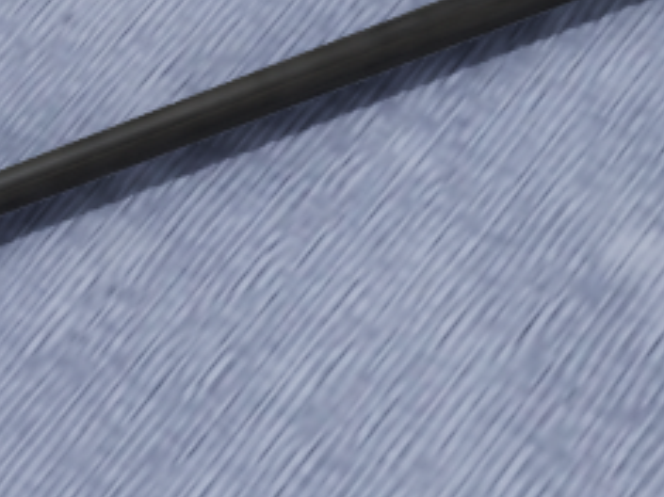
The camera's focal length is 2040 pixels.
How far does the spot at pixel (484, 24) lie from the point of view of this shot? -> Its depth is about 21 cm.
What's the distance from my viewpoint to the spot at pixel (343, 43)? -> Maybe 21 cm.
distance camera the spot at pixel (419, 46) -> I'd estimate 21 cm.
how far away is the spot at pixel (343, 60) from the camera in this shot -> About 21 cm from the camera.
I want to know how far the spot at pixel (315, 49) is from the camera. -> Its depth is about 21 cm.
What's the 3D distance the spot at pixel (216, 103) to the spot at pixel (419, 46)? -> Best guess: 2 cm.
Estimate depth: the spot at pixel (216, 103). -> 21 cm or so.
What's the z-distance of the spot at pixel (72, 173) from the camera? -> 21 cm or so.
